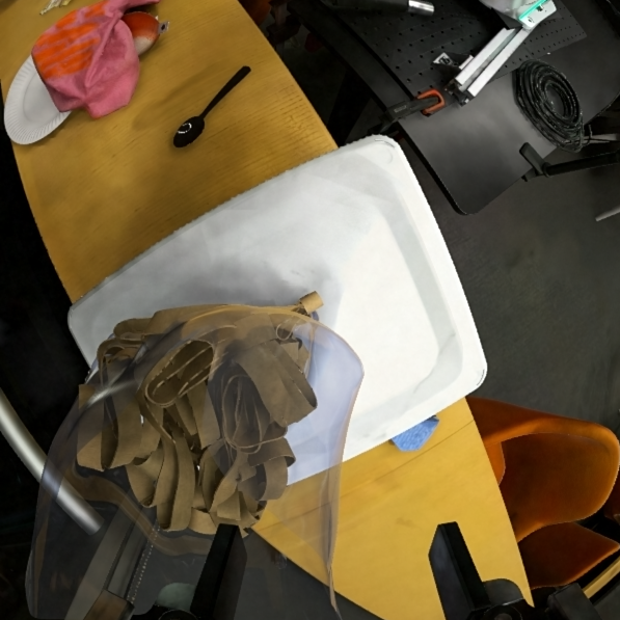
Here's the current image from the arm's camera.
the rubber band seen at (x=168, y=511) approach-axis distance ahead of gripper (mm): 25
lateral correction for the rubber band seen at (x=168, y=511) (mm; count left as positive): +89
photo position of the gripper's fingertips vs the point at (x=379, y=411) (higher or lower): lower
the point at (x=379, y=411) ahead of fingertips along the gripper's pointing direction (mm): 191
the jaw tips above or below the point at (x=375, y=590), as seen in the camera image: above
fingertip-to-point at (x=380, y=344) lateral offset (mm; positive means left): -41
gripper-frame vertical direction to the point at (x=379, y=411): down
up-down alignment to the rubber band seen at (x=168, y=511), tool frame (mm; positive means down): +31
